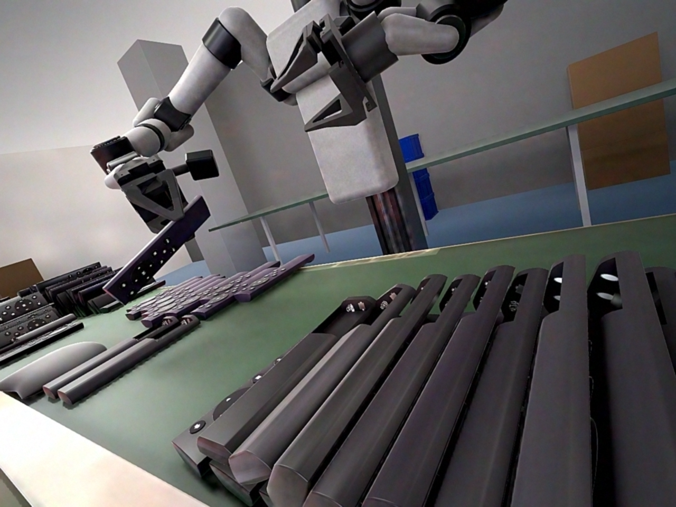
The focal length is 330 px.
> Longest visible extent of the dark purple remote housing at x=134, y=279?
About 16.8 cm.
> depth from camera for the dark remote at x=448, y=395
About 12.4 cm.
